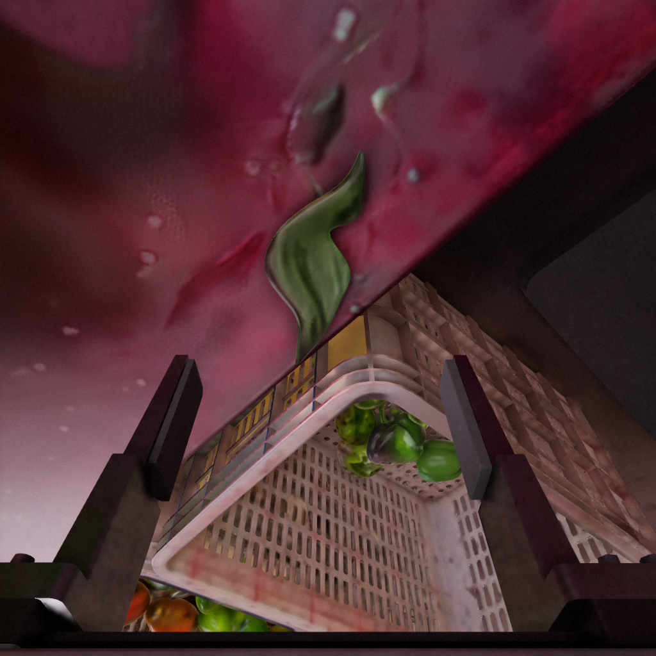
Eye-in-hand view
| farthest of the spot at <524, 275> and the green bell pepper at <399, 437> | The green bell pepper at <399, 437>. |
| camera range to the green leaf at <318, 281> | 0.18 meters. |
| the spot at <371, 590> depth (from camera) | 0.64 meters. |
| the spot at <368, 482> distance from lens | 0.79 meters. |
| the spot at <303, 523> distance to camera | 0.63 meters. |
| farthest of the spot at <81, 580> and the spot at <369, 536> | The spot at <369, 536>. |
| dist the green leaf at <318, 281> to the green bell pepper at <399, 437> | 0.53 meters. |
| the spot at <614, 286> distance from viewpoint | 0.55 meters. |
